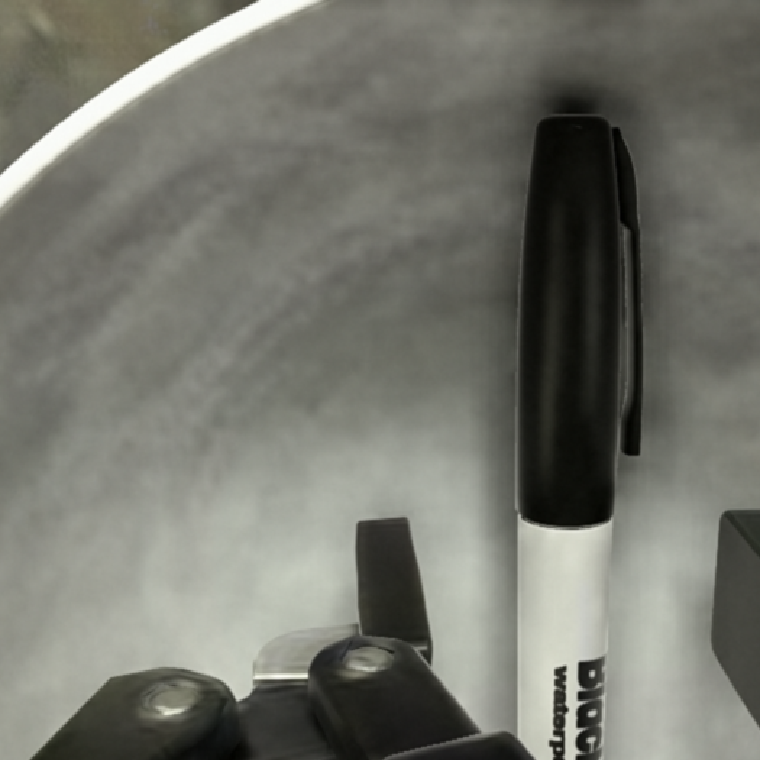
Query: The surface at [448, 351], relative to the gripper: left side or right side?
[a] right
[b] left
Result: b
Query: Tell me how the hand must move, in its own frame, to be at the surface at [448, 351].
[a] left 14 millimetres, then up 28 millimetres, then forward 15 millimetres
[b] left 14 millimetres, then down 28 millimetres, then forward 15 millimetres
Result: a
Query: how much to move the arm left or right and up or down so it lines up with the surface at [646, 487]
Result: right 15 millimetres, then up 7 millimetres
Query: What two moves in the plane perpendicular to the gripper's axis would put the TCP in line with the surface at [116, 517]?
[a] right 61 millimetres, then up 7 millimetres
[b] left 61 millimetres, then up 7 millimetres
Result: b
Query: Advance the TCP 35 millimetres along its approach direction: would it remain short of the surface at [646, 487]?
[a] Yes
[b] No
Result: b
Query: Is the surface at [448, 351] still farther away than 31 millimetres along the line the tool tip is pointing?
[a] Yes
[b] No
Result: b
